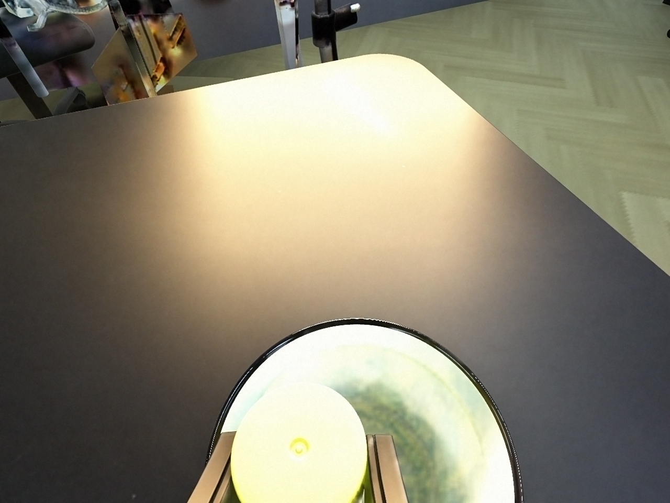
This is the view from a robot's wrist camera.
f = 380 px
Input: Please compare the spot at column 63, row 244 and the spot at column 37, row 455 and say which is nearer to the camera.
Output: spot at column 37, row 455
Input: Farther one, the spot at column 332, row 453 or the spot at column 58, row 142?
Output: spot at column 58, row 142
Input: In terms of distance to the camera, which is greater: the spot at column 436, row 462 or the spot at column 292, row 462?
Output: spot at column 436, row 462
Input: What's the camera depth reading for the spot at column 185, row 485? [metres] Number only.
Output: 0.185
